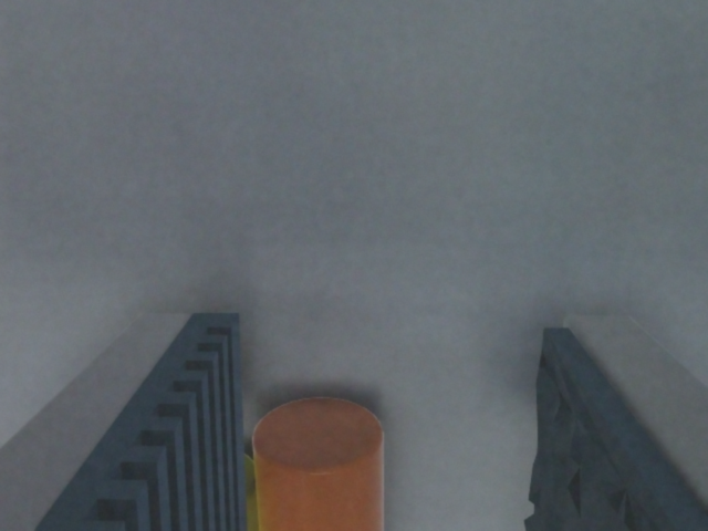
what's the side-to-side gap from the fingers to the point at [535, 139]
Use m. Right by 0.016 meters.
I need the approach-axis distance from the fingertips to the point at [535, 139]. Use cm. Approximately 1.7 centimeters.
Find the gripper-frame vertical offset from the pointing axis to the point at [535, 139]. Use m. Up by 0.026 meters.
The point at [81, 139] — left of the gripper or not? Yes.
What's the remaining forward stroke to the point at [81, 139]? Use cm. Approximately 1.7 centimeters.
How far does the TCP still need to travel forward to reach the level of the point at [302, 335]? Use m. Approximately 0.020 meters.
